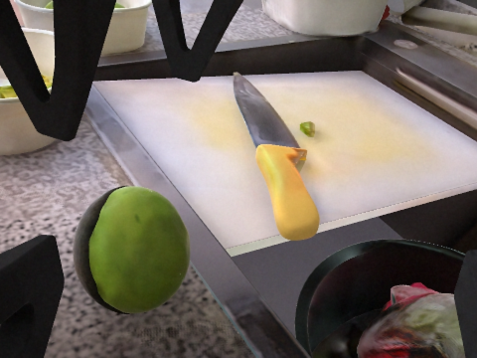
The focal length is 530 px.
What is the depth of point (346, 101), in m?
0.608
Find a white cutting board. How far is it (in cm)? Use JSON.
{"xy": [360, 122], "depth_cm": 56.5}
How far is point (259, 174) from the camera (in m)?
0.429
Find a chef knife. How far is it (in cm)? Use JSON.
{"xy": [267, 131], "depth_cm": 48.4}
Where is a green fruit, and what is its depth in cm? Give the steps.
Pixel: (122, 254)
Edges: (140, 186), (140, 313)
Span in the image = 313 - 186 = 127 px
Physical span ~ 6.6 cm
Distance from the camera = focal length * physical span / span in the image = 530 * 6.6 / 127 = 27.5 cm
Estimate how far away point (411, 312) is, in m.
0.380
